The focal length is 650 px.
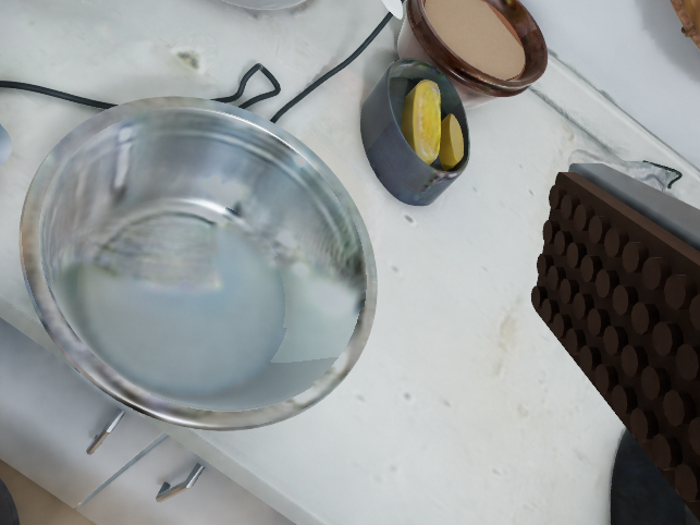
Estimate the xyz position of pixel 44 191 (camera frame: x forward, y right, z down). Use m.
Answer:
(0.380, -0.187, -0.043)

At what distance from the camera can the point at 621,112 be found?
2.683ft

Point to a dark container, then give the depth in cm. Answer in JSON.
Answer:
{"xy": [389, 104], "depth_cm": 60.7}

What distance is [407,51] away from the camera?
0.707m

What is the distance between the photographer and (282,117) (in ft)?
2.023

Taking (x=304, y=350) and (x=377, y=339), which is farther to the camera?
(x=377, y=339)

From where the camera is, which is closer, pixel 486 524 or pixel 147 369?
pixel 147 369

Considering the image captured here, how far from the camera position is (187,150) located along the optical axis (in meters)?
0.491

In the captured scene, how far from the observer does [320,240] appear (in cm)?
51.3

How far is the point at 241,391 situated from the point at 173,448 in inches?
5.72

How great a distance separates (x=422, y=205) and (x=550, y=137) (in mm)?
247

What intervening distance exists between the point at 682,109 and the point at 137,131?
64.1 cm

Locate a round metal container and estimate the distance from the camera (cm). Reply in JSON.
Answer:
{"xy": [212, 309], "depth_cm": 49.7}

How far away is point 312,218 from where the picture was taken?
51.4cm

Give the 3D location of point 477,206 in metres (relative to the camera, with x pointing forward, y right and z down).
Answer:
(0.691, 0.130, -0.058)

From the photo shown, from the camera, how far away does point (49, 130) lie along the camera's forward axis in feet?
1.621

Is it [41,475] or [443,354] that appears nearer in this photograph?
[443,354]

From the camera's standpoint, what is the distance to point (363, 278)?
47.8cm

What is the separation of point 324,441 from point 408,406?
0.085 m
